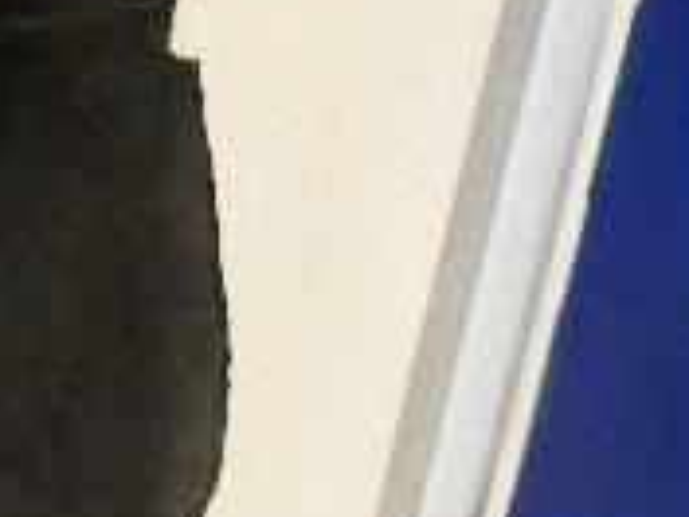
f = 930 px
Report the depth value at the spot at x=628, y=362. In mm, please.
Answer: approx. 747 mm
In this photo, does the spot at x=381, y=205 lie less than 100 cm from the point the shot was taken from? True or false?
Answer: true
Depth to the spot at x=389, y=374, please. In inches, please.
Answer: approx. 27 in
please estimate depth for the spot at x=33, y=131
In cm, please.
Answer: approx. 16 cm
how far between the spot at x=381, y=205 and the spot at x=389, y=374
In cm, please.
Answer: approx. 16 cm
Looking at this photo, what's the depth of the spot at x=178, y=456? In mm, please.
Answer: approx. 232 mm
